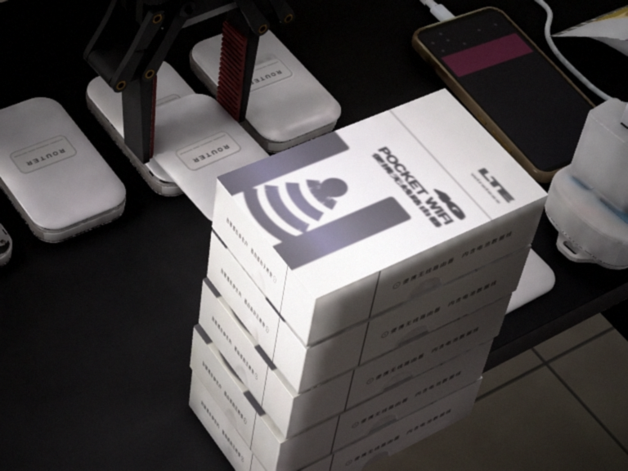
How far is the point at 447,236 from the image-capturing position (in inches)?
28.21

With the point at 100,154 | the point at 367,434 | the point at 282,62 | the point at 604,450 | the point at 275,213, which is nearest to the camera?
the point at 275,213

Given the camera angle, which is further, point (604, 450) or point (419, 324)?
point (604, 450)

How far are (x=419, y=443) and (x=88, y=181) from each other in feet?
2.97

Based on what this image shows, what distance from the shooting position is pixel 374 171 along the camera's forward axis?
740mm

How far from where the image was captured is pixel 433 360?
0.80 m

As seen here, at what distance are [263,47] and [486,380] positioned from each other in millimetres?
883

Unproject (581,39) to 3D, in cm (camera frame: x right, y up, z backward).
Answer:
(19.9, 14.6, -112.1)

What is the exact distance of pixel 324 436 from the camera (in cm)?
78.4

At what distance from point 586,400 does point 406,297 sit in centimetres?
115.1

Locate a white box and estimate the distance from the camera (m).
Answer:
(324,206), 0.720 m

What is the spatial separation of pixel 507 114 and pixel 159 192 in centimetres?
25.2

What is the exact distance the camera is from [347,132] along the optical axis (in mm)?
756

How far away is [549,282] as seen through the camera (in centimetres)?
95.1

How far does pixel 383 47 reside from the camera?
108.8cm

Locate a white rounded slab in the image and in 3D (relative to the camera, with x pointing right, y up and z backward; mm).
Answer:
[69, 190], at (-151, 28, -935)

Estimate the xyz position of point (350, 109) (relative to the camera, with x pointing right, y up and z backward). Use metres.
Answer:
(0.025, 0.087, -1.041)

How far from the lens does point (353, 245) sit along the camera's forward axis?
706mm

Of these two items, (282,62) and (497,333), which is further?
(282,62)
